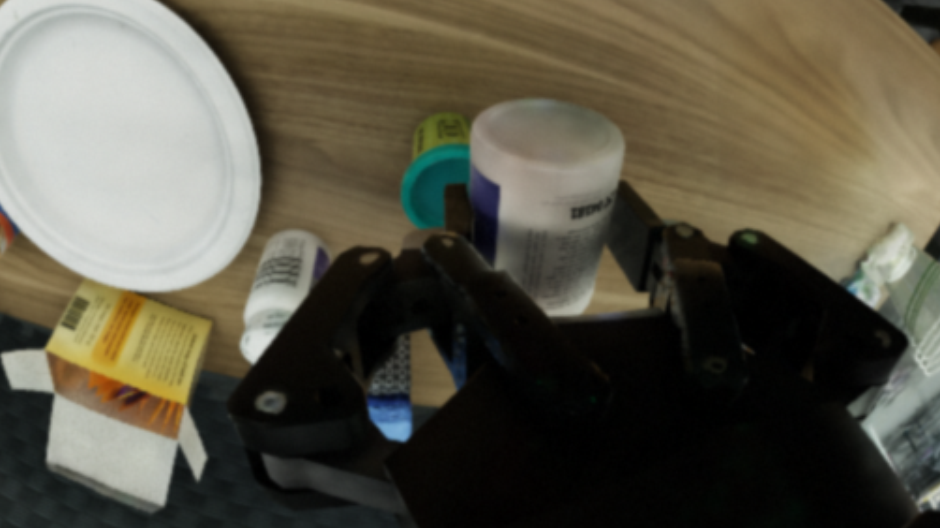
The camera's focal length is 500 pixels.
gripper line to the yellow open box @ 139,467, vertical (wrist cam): 10.1 inches down
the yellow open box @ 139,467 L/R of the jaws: left
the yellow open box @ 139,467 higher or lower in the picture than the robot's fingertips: lower
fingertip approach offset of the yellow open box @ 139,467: 1.8 inches
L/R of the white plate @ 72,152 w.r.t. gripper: left
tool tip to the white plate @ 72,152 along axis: 4.1 inches
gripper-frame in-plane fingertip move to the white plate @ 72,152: 10.5 inches left, 0.6 inches down
